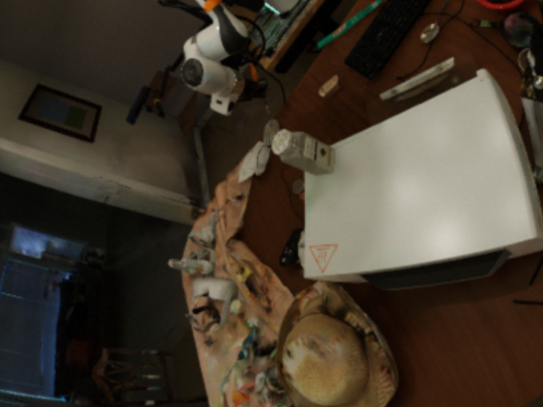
Input: I'd like the distance from the camera to the white toaster oven near [461, 142]. A rough figure will do. Don't use digits.
Output: Thirteen inches
Input: Can you measure the straw hat near [314, 358] to the white toaster oven near [461, 142]? A rough figure will do. Don't use digits.
Output: Sixteen inches
Input: Depth of the straw hat near [314, 358] from the viewer? A rough figure will do. Don't use digits.
Output: Twenty inches
Input: Would you say the spot at pixel [229, 394] is behind the black keyboard near [411, 3], depth-wise, from the camera's view? Yes or no?
Output: Yes
Input: The spot at pixel [292, 208] farther than the spot at pixel [370, 135] by? A rough figure will do. Don't use digits.
Output: Sixteen inches
Input: What's the 3D distance the spot at pixel [370, 135] to the black keyboard near [411, 3]? A rough figure will do. Don't use digits.
Output: Nineteen inches
